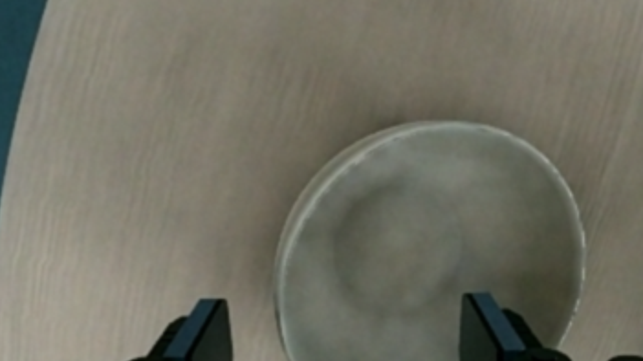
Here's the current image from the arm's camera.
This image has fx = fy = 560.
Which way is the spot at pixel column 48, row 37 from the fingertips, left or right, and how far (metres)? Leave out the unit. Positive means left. 0.099
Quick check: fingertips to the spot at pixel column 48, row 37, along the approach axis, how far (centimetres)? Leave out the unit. 3.5
